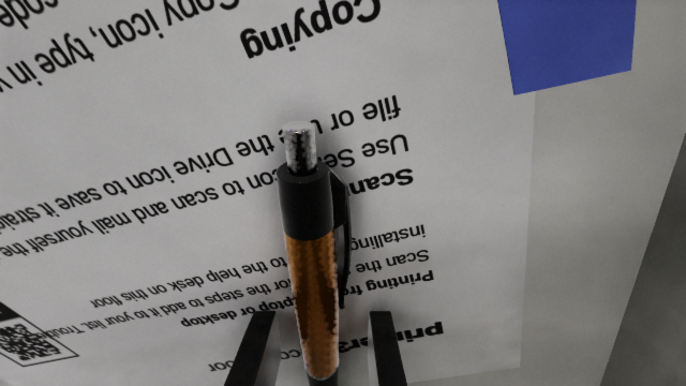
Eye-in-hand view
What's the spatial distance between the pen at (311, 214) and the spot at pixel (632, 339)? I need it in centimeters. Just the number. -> 15.8
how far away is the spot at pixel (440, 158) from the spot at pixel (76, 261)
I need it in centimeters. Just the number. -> 10.5
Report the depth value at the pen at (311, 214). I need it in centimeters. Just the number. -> 5.8
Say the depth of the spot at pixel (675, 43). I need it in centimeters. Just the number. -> 5.3
